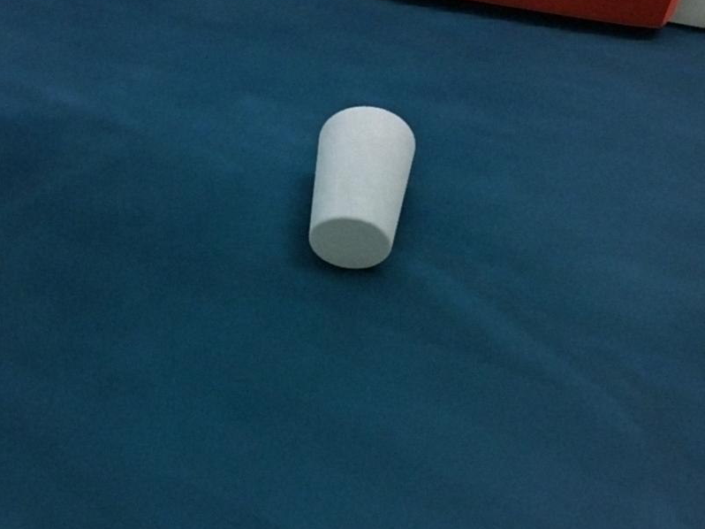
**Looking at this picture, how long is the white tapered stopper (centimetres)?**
3.2cm

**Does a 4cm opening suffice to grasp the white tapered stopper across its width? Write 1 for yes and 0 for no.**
1

